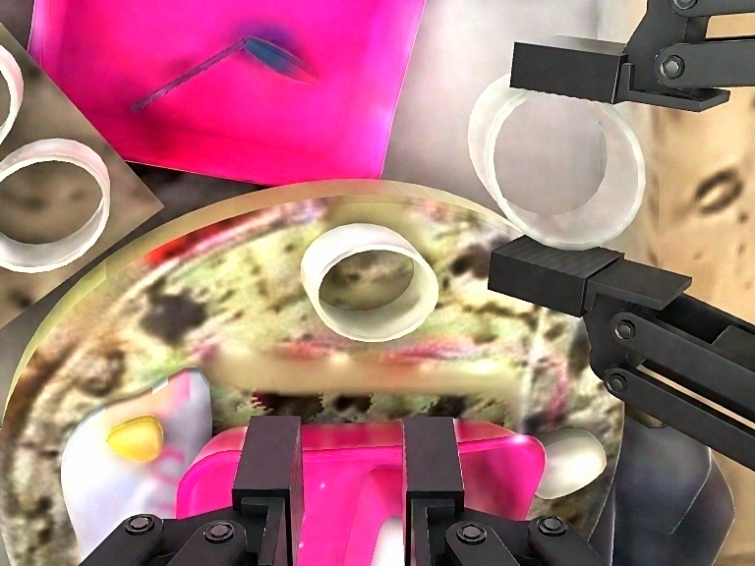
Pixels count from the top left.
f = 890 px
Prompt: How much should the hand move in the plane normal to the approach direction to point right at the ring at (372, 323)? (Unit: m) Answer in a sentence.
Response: To center the ring at (372, 323) on the tool axis, the gripper moves 0.003 metres to the right and 0.023 metres down.

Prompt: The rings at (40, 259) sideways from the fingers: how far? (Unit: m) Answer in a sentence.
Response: In the left-right direction, the rings at (40, 259) is displaced from the claw by 0.082 metres to the left.

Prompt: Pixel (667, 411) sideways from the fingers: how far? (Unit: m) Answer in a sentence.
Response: In the left-right direction, pixel (667, 411) is displaced from the claw by 0.055 metres to the right.

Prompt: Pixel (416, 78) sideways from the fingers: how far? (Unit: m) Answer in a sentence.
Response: In the left-right direction, pixel (416, 78) is displaced from the claw by 0.017 metres to the right.

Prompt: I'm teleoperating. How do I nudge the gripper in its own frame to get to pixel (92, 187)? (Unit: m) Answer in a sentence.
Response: Using the gripper's own axes, the move from the fingertips to pixel (92, 187) is 0.072 metres to the left, 0.014 metres up and 0.109 metres forward.

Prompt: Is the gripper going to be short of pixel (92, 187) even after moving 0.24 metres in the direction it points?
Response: No.

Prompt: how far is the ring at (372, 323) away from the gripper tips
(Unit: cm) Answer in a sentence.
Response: Measured from the fingertips, the ring at (372, 323) is 10.5 centimetres away.

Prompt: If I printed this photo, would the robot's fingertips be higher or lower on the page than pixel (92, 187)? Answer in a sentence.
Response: In the photo, the robot's fingertips appear lower than pixel (92, 187).

